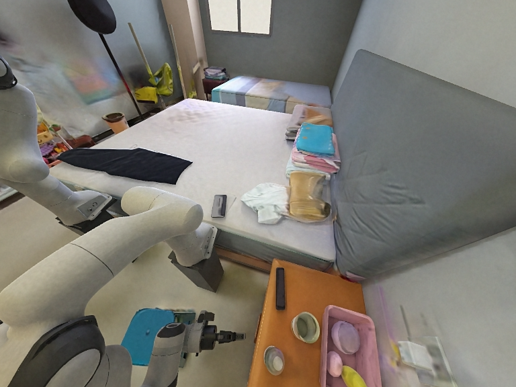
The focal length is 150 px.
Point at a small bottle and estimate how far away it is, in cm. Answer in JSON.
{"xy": [274, 365], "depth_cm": 41.2}
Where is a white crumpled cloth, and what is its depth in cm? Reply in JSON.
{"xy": [268, 205], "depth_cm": 86.4}
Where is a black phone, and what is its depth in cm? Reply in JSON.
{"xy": [217, 205], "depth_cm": 90.9}
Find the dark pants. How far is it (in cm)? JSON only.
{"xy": [148, 164], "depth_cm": 114.2}
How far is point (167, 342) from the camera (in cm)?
51.6
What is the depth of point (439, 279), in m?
0.41
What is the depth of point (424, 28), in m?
0.72
